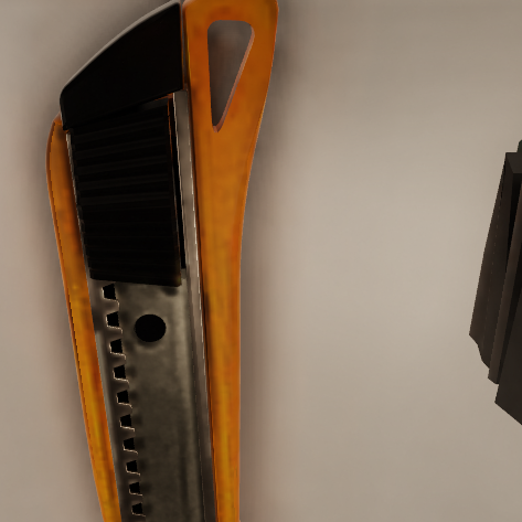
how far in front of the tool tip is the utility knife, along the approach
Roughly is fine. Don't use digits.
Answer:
Three centimetres
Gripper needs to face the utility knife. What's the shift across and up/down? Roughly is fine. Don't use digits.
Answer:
Left one centimetre, down three centimetres
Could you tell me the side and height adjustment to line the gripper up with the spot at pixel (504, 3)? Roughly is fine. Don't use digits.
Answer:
Right five centimetres, up two centimetres
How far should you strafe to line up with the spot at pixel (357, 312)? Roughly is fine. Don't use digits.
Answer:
Right three centimetres
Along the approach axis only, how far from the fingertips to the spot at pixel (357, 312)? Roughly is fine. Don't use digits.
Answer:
Four centimetres
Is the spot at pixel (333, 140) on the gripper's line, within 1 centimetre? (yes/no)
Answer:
No
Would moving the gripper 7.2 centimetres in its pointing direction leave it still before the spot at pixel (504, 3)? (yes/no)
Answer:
No
